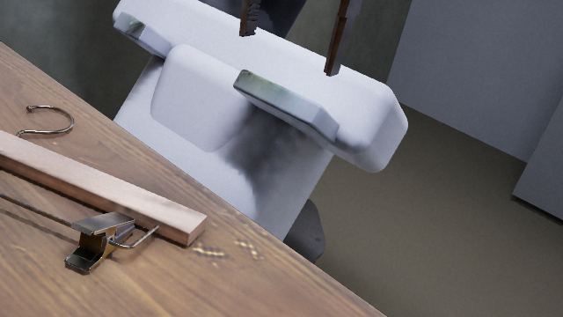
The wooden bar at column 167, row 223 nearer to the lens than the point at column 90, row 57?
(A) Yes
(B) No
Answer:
(A)
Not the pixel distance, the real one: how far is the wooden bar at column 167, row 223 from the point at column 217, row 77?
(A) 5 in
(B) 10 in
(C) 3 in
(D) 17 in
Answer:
(D)
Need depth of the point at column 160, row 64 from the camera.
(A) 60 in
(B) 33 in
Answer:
(B)
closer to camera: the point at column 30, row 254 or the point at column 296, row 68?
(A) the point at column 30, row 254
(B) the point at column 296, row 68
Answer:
(A)
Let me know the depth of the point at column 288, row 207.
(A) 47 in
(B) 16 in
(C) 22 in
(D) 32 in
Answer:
(D)
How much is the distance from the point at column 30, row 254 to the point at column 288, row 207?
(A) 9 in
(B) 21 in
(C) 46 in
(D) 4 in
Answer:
(B)
